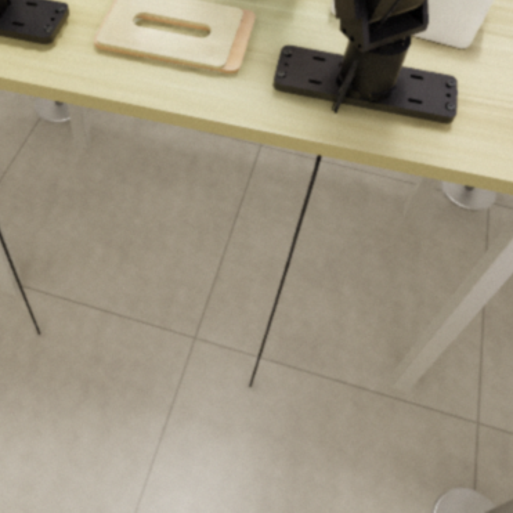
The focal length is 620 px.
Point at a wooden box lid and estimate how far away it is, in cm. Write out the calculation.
Position in the image: (197, 49)
Endpoints: (109, 14), (234, 40)
Size in the image = sqrt((234 - 109)**2 + (40 - 14)**2) = 128 px
Physical size ~ 15.5 cm
Depth = focal length * physical size / size in the image = 620 * 15.5 / 128 = 75.1 cm
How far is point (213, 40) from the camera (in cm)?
72.4
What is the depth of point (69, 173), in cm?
158.7
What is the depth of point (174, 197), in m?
1.555
